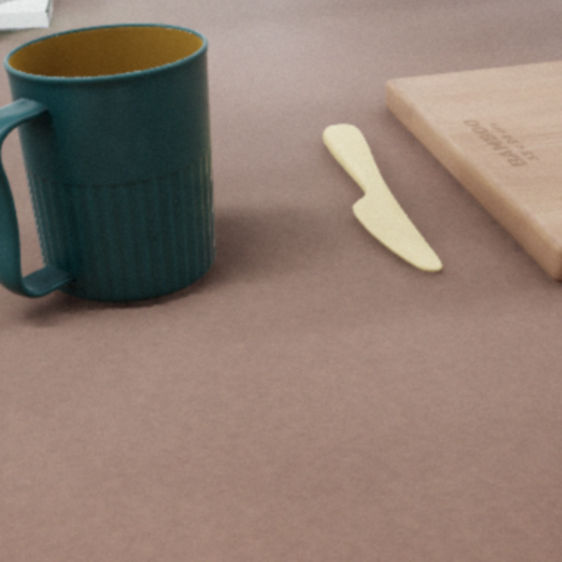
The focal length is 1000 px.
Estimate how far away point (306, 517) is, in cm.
29.4
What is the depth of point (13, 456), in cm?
33.1
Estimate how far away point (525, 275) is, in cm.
41.3
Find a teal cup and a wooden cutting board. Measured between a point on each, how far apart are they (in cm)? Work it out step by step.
Teal cup: pixel (71, 91), depth ~ 37.0 cm
Wooden cutting board: pixel (540, 161), depth ~ 47.2 cm
Gap in the image plane ~ 21.0 cm
Depth gap = 47.2 - 37.0 = 10.2 cm
Straight-line distance = sqrt(gap in the image plane**2 + depth gap**2) = sqrt(21.0**2 + 10.2**2) = 23.3 cm
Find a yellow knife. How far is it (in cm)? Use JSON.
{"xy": [337, 139], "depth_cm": 54.6}
